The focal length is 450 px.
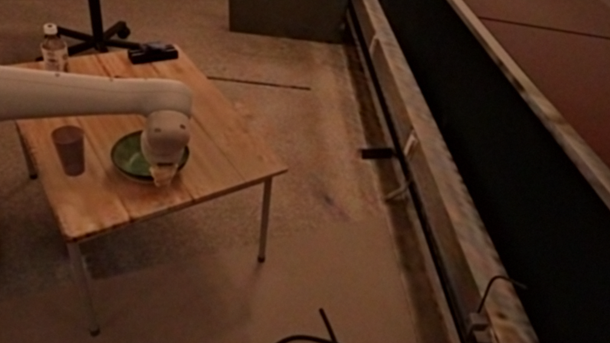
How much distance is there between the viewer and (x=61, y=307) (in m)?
1.351

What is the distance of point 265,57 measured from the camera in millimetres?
2766

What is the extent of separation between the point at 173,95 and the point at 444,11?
4.575 ft

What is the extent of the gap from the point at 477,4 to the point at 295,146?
38.07 inches

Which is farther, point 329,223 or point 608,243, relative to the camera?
point 329,223

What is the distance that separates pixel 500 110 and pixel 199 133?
35.64 inches

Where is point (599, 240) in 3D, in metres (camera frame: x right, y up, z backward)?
(0.619, -0.144, -0.957)

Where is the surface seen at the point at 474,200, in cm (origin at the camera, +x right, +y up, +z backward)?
(54.5, -9.2, -145.9)

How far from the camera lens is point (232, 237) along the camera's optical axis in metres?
1.668

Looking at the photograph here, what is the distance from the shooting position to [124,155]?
3.931 ft

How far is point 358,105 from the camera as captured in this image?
2.520 meters

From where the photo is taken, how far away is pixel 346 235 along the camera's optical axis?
1774 millimetres

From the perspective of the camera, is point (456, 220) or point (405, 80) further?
point (405, 80)

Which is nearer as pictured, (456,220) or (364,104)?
(456,220)

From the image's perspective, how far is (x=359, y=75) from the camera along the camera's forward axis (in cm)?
279.3

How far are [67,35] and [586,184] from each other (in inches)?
95.14

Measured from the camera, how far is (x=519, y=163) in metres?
1.252
